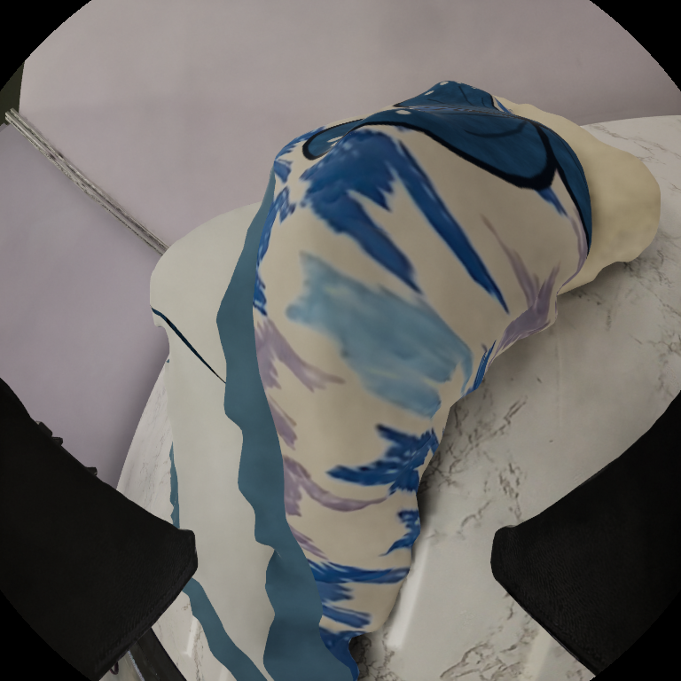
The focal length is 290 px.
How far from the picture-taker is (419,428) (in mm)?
116

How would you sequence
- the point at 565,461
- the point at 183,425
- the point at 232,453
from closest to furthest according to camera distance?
the point at 565,461, the point at 232,453, the point at 183,425

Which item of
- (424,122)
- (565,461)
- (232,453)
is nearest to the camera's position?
(424,122)

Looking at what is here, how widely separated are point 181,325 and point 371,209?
24.0cm

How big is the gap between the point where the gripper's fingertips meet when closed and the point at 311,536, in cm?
8.9

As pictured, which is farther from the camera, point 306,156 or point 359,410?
point 306,156

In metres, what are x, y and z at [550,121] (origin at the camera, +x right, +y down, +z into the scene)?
(0.162, -0.169, 0.137)

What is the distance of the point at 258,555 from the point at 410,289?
22.3 centimetres

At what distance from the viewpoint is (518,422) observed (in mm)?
138

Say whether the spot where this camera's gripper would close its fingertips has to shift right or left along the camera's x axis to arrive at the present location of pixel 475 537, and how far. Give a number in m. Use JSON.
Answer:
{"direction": "right", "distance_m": 0.071}

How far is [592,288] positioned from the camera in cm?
14.0

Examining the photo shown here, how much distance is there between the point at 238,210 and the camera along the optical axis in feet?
0.856

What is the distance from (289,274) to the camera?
11.3cm

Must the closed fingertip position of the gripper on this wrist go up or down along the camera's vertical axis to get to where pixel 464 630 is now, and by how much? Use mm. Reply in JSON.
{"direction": "down", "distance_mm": 99}

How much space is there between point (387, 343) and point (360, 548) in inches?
4.24

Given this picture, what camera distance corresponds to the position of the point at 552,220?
94mm

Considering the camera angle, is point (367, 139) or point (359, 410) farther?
point (359, 410)

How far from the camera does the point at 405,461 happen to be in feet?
0.383

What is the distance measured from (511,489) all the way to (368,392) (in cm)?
9.9

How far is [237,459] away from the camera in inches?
9.15

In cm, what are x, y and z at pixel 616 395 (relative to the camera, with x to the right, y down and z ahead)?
(14.9, 3.0, 10.5)

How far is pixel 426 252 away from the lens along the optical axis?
97 mm

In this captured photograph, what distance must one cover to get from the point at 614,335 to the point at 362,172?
0.168 meters

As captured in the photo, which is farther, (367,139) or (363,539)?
(363,539)

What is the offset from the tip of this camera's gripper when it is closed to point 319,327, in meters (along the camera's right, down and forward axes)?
(-0.008, -0.056, 0.048)

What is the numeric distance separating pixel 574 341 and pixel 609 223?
7.4 cm

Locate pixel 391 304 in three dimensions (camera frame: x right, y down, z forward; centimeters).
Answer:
(1.8, -1.2, 10.0)
